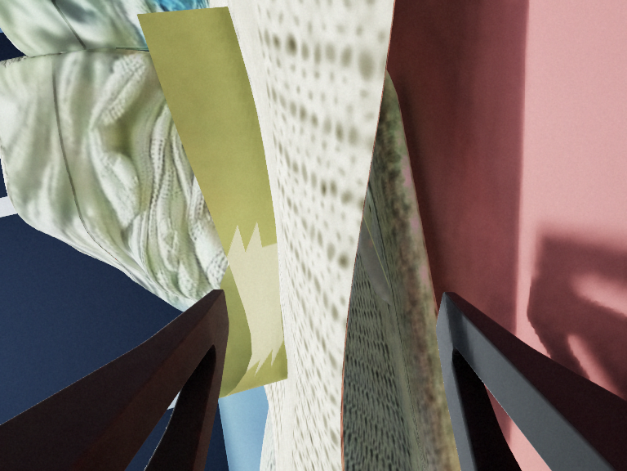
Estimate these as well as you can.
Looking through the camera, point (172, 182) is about 704 millimeters away.
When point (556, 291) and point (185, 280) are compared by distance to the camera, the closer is point (556, 291).
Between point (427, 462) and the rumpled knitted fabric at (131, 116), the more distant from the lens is the rumpled knitted fabric at (131, 116).
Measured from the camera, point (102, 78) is 752 millimeters away.
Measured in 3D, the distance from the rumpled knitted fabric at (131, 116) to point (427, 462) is 736 millimeters.
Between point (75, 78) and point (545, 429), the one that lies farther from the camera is point (75, 78).
